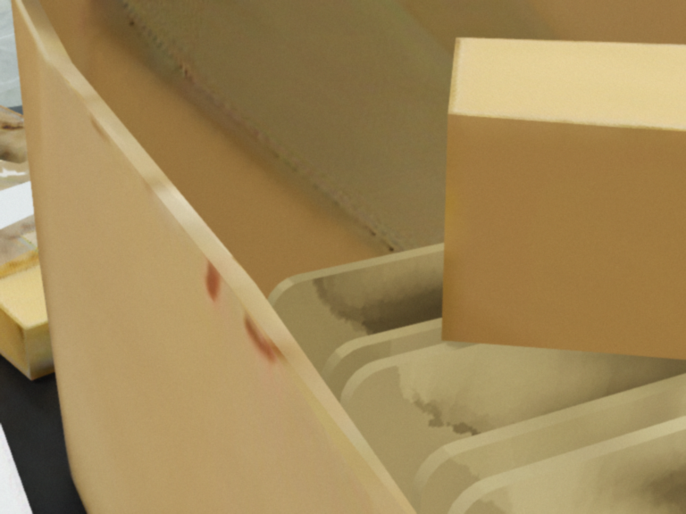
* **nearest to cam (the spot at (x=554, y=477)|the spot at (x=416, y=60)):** The spot at (x=554, y=477)
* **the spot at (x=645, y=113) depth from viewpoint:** 20 cm
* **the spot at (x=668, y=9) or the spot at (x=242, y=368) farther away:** The spot at (x=668, y=9)
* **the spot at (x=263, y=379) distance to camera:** 14 cm
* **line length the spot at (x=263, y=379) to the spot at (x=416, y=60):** 17 cm
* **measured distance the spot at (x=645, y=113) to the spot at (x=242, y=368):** 9 cm
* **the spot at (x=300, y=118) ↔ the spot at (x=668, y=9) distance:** 10 cm
